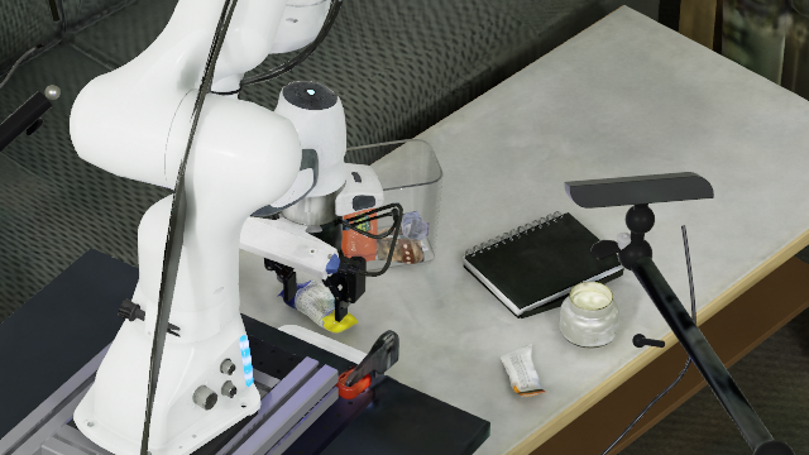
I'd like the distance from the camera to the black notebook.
12.9 ft

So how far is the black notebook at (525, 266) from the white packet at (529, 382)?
0.8 ft

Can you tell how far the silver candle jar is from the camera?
12.6 ft

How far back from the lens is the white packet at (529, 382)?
12.3 ft

